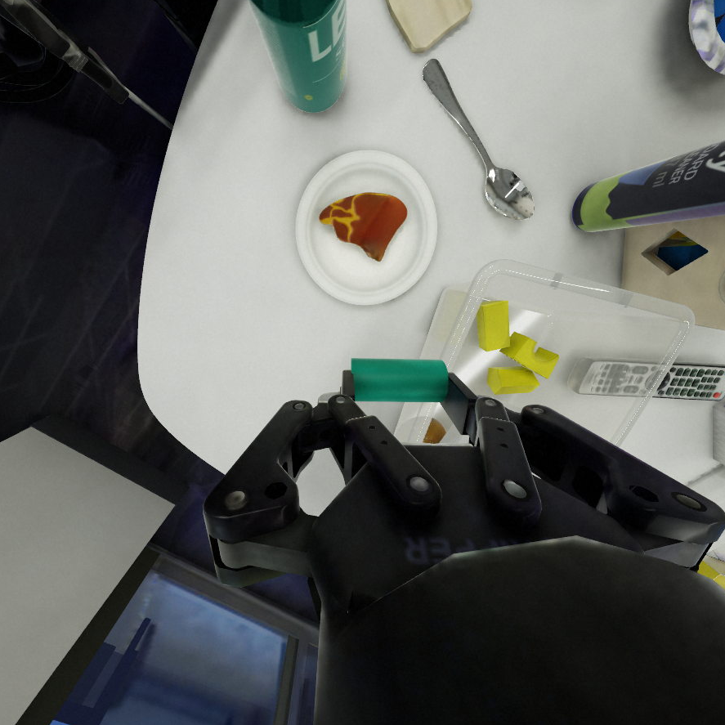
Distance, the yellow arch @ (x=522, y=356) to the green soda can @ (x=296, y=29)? 35.1cm.
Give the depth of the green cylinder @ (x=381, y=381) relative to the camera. 15.5cm.
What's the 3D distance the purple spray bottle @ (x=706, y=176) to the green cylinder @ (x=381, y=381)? 26.8cm.
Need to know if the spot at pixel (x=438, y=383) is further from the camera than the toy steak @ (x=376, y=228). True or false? False.
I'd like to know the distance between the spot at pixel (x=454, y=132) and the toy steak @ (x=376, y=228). 12.2cm.
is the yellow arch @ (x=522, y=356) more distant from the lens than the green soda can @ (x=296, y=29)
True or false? True.
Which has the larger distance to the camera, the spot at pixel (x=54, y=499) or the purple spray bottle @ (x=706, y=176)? The spot at pixel (x=54, y=499).
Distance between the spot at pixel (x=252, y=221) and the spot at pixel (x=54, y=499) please 147.5cm.
